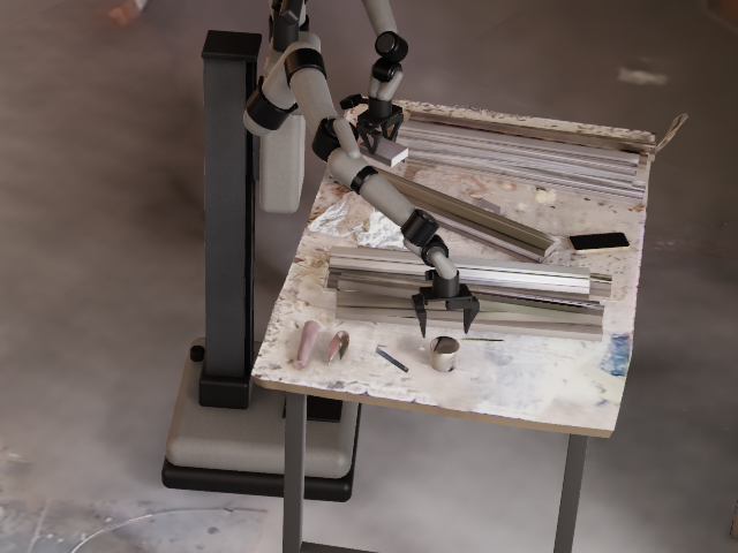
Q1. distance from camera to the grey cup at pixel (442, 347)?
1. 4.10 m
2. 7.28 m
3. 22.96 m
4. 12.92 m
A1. 1

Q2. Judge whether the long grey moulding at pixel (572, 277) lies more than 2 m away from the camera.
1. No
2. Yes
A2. 2

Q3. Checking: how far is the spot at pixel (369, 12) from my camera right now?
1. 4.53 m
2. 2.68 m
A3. 1

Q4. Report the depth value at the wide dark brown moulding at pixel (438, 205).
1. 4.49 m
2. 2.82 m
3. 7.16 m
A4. 1

